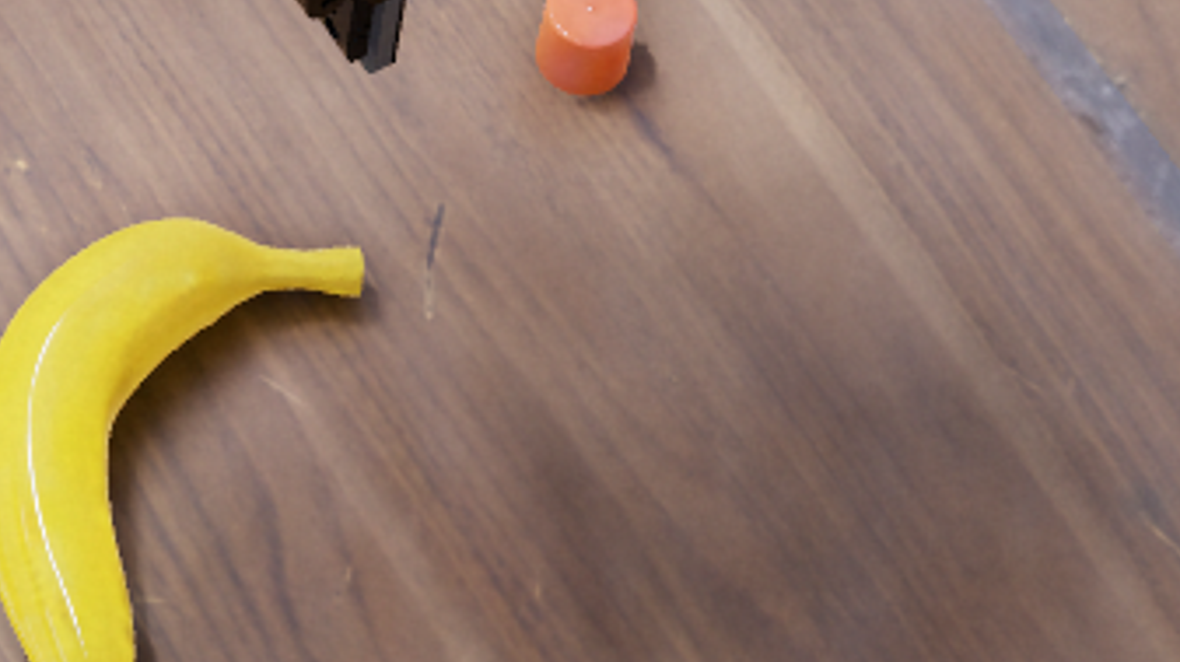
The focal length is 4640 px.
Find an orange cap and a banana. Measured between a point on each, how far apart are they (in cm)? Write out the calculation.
Orange cap: pixel (586, 43), depth ≈ 131.8 cm
Banana: pixel (57, 394), depth ≈ 124.4 cm
Offset across the image ≈ 17.8 cm
Depth offset = 131.8 − 124.4 = 7.4 cm
Straight-line distance = √(offset across the image² + depth offset²) = √(17.8² + 7.4²) = 19.3 cm
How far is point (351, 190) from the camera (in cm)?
131.9
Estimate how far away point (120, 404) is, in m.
1.263
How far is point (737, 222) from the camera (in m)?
1.329
